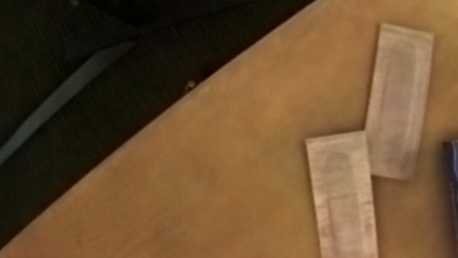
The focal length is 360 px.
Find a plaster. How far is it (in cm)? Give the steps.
Pixel: (336, 184)
Endpoints: (316, 210), (373, 203)
Size in the image = sqrt((373 - 316)^2 + (210 - 203)^2) = 57 px
Physical size ≈ 3.5 cm
Depth = focal length * physical size / size in the image = 360 * 3.5 / 57 = 22.1 cm
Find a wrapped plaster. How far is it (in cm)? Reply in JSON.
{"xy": [387, 101], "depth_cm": 20.4}
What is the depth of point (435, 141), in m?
0.203
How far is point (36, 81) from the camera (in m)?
1.071
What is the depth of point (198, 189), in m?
0.219
